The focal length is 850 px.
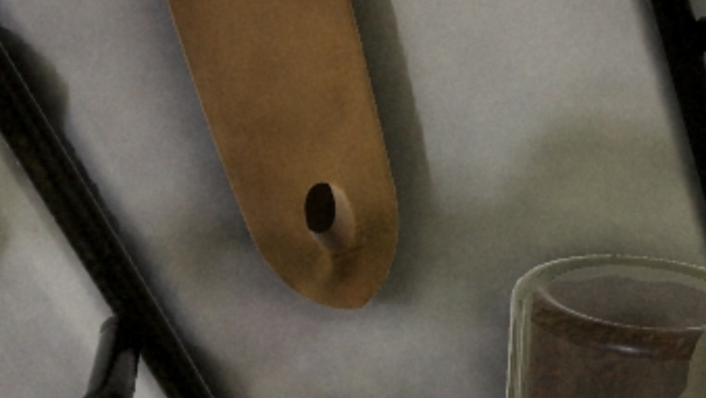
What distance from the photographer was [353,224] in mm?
130

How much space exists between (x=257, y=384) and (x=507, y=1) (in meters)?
0.078

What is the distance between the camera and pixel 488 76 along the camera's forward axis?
0.146 meters

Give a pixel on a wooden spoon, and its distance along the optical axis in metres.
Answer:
(309, 63), 0.123 metres

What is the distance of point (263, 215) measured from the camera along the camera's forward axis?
0.415 ft

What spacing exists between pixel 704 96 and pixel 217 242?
0.093m

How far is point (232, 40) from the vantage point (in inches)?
4.70

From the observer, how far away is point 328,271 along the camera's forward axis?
0.131 metres

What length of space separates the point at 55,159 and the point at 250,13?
3.7 cm

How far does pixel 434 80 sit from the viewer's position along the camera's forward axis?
144mm

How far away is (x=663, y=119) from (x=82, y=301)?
110 mm

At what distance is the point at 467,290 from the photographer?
0.509 feet

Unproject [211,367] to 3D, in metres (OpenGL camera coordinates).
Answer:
(-0.024, -0.029, -0.147)

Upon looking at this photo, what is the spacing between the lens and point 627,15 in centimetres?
15.1

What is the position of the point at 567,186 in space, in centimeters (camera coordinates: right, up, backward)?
(4.0, 0.2, -15.6)
